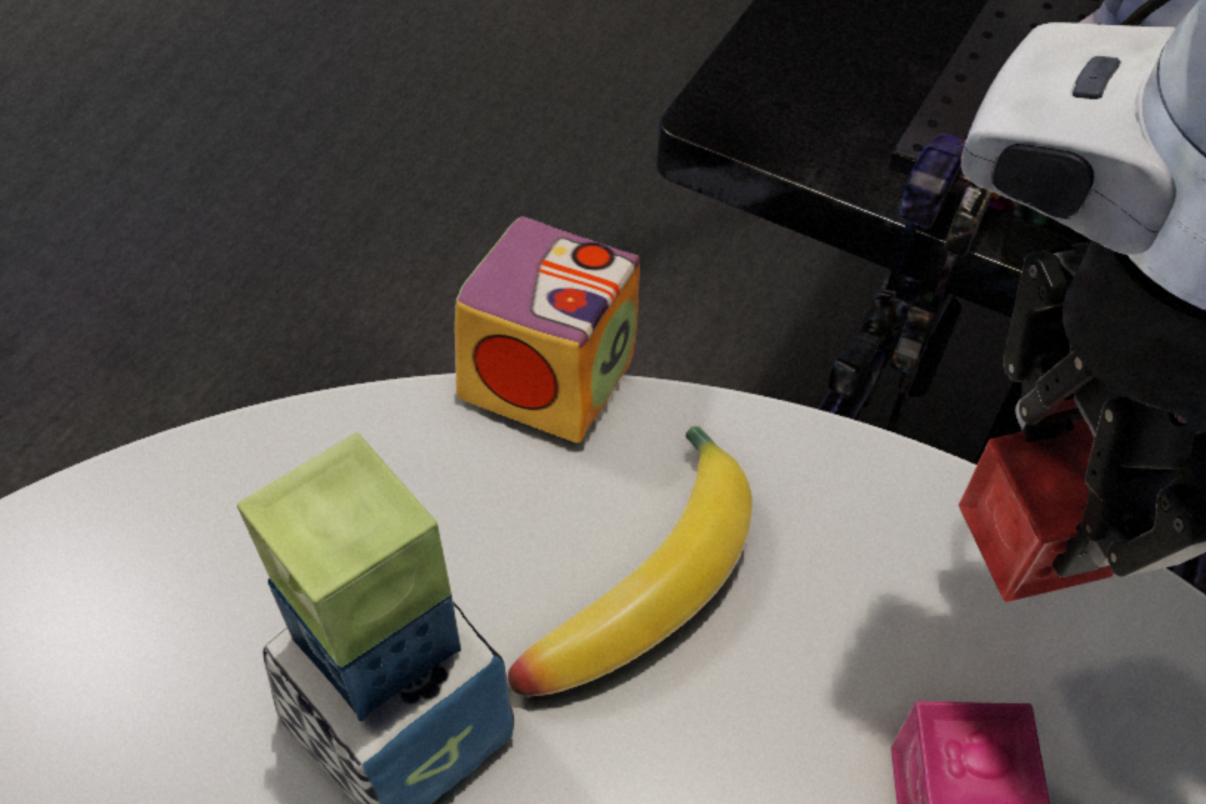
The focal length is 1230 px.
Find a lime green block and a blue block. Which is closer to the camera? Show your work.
Lime green block: pixel (320, 550), depth: about 44.6 cm
Blue block: pixel (428, 635), depth: about 51.6 cm
Comparison: 44.6 < 51.6
Closer to the camera: lime green block
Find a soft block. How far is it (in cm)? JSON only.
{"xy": [430, 739], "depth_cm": 53.5}
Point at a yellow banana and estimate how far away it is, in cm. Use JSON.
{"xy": [594, 649], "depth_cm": 59.8}
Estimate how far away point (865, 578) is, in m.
0.655
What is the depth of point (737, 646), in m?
0.633
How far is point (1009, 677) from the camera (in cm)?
62.6
